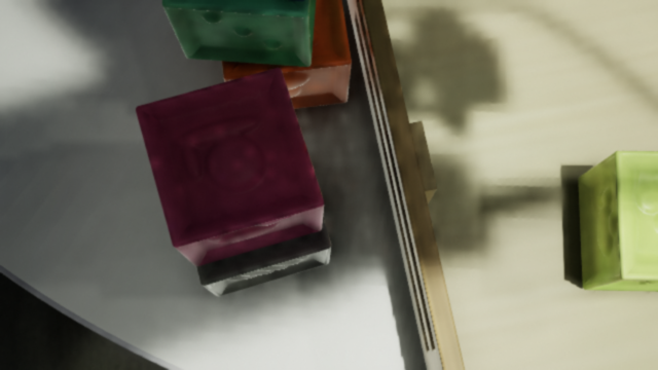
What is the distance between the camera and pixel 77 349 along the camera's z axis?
110.1 centimetres

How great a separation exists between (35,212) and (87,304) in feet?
0.168

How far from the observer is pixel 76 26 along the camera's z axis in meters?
0.414

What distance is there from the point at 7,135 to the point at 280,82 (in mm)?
173

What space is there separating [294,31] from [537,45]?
14.3 cm

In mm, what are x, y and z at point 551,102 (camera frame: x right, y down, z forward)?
(107, -40, 402)

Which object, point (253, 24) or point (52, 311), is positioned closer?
point (253, 24)

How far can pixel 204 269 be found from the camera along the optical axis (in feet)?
1.099

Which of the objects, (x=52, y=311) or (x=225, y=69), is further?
(x=52, y=311)

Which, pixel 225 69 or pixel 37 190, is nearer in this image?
pixel 225 69

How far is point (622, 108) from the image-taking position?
40.1cm

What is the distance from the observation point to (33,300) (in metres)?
1.115

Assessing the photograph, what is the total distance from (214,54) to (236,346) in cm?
13.2

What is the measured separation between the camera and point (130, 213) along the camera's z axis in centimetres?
39.4

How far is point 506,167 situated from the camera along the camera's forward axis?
39.4 cm

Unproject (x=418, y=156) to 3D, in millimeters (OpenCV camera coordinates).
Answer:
(37, -12, 346)

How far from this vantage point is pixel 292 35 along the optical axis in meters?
0.331
